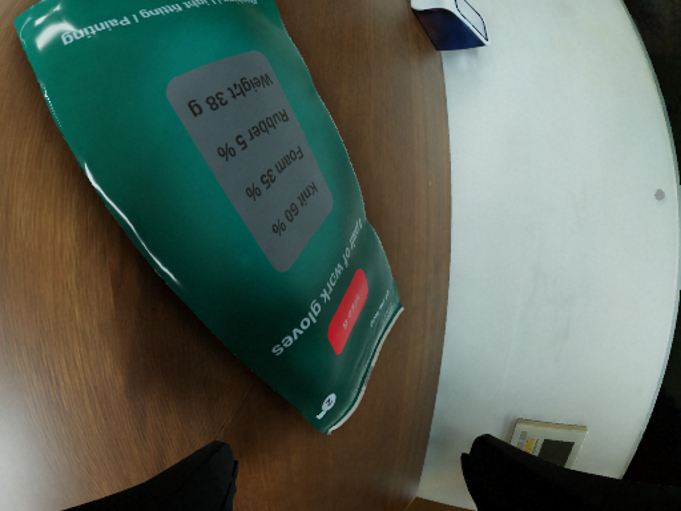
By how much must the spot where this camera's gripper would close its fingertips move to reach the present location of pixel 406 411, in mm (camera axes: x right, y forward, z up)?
(78, 252, -132)

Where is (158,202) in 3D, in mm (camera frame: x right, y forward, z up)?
(-61, 86, 18)

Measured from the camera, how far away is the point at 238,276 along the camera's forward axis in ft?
0.37

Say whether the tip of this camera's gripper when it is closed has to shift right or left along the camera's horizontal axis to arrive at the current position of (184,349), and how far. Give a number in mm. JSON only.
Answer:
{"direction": "left", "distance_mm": 71}

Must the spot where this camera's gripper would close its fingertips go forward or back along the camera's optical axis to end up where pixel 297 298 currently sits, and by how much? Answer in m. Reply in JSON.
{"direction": "forward", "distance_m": 0.064}

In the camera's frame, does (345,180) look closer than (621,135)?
Yes

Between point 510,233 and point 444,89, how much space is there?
252 millimetres

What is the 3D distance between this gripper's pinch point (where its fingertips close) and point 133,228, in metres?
0.10

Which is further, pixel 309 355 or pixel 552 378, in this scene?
pixel 552 378

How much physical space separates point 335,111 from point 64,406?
222 millimetres

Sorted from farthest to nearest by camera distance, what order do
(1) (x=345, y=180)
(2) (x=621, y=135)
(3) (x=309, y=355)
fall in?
1. (2) (x=621, y=135)
2. (1) (x=345, y=180)
3. (3) (x=309, y=355)

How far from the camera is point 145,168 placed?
81mm

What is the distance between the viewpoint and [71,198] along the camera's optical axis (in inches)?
2.82

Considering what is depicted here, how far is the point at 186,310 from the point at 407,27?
1.296 feet

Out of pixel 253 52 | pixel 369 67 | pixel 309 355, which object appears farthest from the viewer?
pixel 369 67

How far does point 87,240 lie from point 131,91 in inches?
2.13

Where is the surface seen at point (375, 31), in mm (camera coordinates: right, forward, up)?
(34, 230, 219)

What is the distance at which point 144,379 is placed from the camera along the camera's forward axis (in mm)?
95

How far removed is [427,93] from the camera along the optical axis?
0.34 m

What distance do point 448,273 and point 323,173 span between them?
12.74 inches

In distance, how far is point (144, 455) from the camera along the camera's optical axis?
0.294ft

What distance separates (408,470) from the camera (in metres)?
0.37

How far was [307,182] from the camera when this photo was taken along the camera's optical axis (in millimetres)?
145

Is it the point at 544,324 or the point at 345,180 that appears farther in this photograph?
the point at 544,324

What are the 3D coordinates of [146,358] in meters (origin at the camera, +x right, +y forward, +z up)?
(-0.079, 0.097, -0.042)

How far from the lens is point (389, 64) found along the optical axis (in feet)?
0.83

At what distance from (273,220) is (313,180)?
0.04 meters
